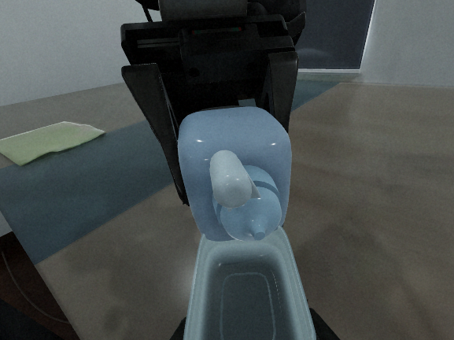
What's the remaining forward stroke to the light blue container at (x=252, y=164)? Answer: 0.026m
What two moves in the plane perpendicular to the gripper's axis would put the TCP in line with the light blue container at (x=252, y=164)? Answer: right by 0.002m, then up by 0.064m
